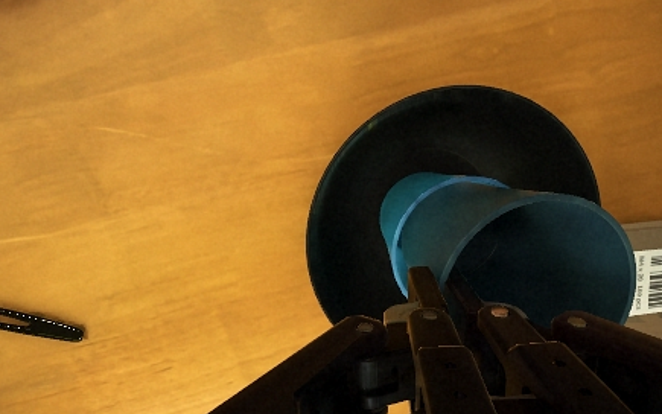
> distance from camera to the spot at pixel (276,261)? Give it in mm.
Around 307 millimetres
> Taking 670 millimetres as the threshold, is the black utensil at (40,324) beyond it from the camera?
Nope
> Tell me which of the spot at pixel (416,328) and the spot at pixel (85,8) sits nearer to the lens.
The spot at pixel (416,328)
